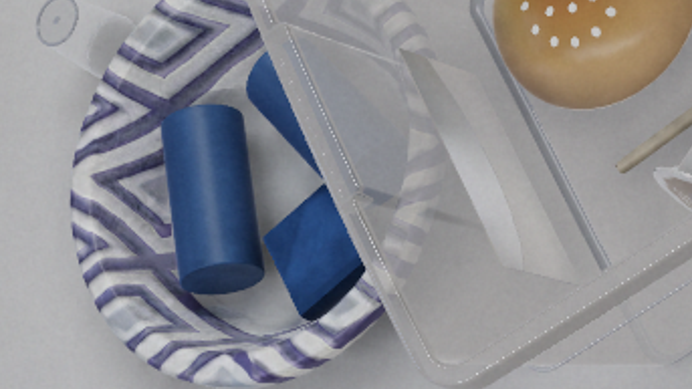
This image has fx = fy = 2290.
Where along the depth axis is the wooden chopstick @ [672, 132], counting from the camera, in metres? Digits only. -> 0.711
Need depth of the blue cylinder @ [224, 230] from the camera. In metres, please. Digits only. -> 0.770
Is it more than 2 m from the camera to the surface at [116, 182]? -> nope
